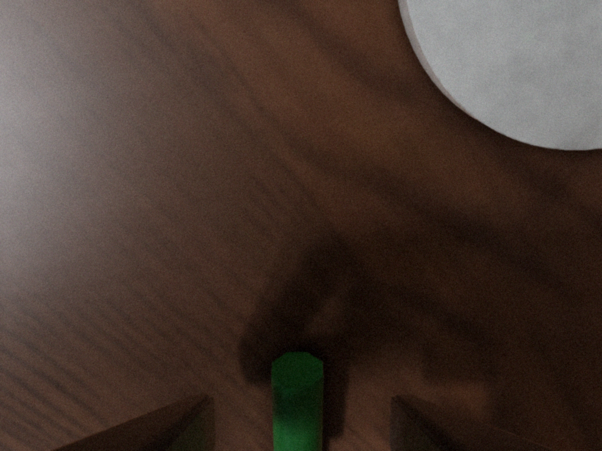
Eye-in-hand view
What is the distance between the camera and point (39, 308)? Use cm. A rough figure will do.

14 centimeters.

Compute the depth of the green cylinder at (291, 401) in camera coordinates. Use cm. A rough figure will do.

13 centimeters.

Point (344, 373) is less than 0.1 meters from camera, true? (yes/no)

No.

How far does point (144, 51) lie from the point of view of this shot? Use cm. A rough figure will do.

12 centimeters.

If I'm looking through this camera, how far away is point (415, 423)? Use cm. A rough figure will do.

11 centimeters.

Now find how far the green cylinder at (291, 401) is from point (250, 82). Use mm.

82 millimeters.

